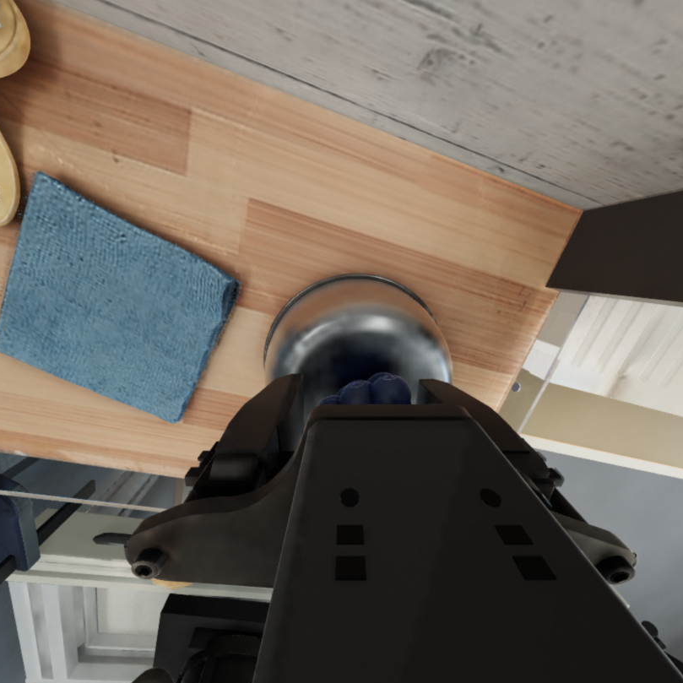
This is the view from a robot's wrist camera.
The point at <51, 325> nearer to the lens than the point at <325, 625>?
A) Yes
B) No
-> B
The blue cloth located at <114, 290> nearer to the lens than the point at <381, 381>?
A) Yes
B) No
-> B
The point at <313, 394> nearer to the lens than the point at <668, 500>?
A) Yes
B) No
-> A
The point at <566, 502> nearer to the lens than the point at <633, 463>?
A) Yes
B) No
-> A
